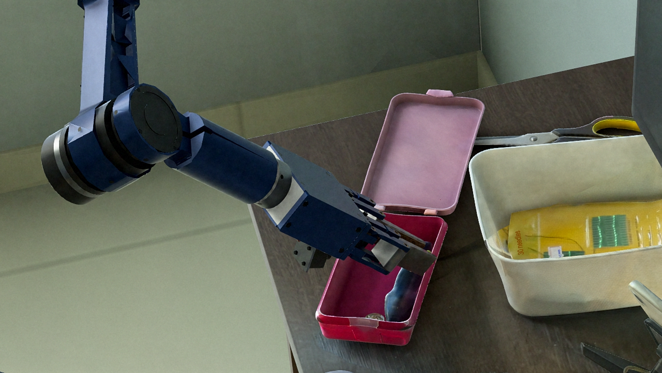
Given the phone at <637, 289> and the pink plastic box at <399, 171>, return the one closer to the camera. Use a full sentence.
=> Of the phone at <637, 289> and the pink plastic box at <399, 171>, the shallower in depth is the phone.
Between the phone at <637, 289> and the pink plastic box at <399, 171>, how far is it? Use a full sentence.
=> The distance from the pink plastic box at <399, 171> to the phone at <637, 289> is 0.43 metres.
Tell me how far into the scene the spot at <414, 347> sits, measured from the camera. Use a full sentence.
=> The z-distance from the camera to the spot at <414, 347> is 2.20 metres.
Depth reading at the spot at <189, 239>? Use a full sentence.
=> The depth of the spot at <189, 239> is 3.54 metres.
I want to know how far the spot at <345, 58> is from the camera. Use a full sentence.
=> The spot at <345, 58> sits 3.66 metres from the camera.
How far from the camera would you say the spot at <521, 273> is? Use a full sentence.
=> From the viewpoint of this photo, the spot at <521, 273> is 2.16 metres away.
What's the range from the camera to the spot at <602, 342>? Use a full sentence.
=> Seen from the camera, the spot at <602, 342> lies at a depth of 2.19 metres.
